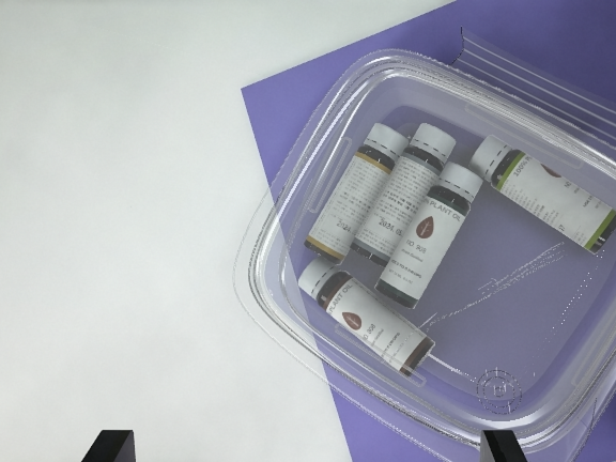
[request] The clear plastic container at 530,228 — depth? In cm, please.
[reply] About 30.6cm.
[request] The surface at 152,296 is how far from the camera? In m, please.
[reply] About 0.425m.
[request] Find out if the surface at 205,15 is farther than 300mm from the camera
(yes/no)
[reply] Yes.
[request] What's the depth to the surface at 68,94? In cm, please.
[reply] About 45.8cm.
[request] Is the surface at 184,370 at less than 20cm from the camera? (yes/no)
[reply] No.
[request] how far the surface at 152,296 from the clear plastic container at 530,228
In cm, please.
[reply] About 23.0cm.
